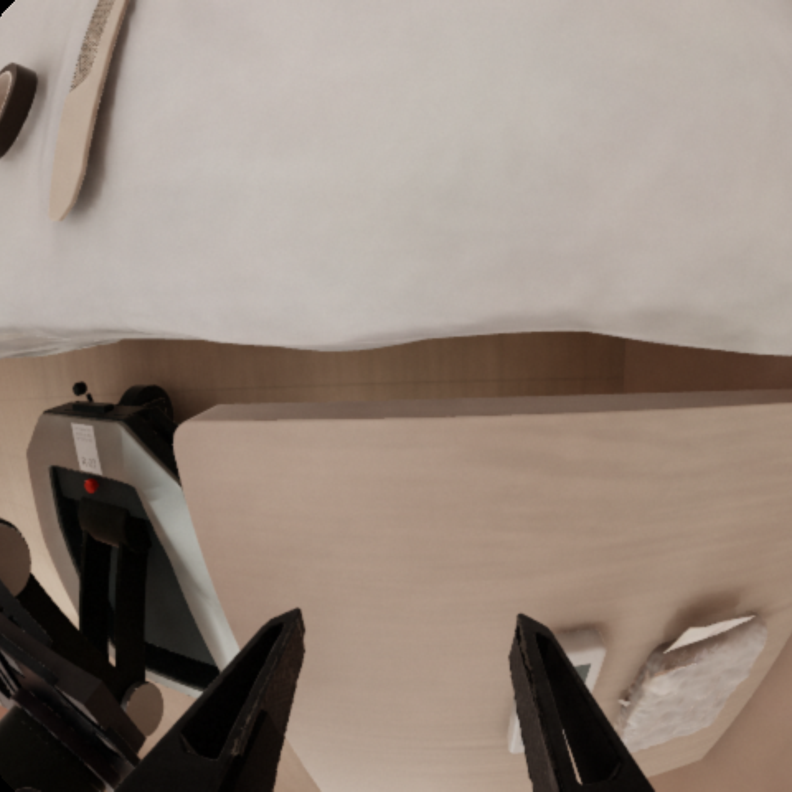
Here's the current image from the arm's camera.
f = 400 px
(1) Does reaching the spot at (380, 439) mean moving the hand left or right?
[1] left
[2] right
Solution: [1] left
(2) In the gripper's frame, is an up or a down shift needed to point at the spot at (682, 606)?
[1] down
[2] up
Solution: [1] down
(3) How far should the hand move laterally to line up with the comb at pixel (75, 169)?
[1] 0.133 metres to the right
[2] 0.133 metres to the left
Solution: [2] 0.133 metres to the left
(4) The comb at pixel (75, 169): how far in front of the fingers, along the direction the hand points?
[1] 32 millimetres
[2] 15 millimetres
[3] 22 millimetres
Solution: [1] 32 millimetres
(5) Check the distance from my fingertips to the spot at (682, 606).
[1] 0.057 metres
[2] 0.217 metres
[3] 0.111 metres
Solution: [2] 0.217 metres
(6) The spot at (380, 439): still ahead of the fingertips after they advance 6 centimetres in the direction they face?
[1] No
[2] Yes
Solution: [2] Yes
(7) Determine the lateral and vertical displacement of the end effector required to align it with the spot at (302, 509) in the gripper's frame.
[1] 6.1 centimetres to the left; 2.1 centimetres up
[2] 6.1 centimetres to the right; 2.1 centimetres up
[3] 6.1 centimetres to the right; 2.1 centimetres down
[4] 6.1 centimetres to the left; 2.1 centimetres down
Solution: [4] 6.1 centimetres to the left; 2.1 centimetres down
